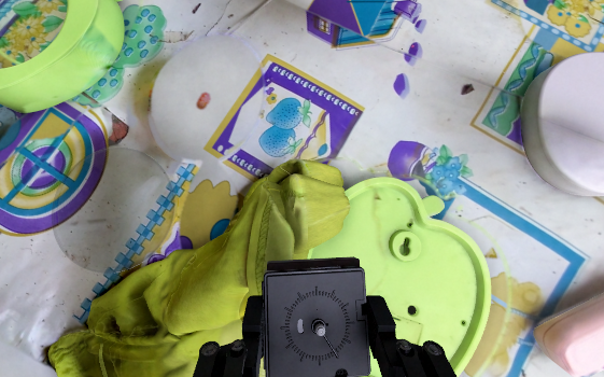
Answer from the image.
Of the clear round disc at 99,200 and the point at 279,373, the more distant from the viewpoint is the clear round disc at 99,200.
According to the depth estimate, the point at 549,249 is twenty-six centimetres from the camera.
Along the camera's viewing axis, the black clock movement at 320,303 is twelve centimetres out.
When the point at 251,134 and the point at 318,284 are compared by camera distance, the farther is the point at 251,134.
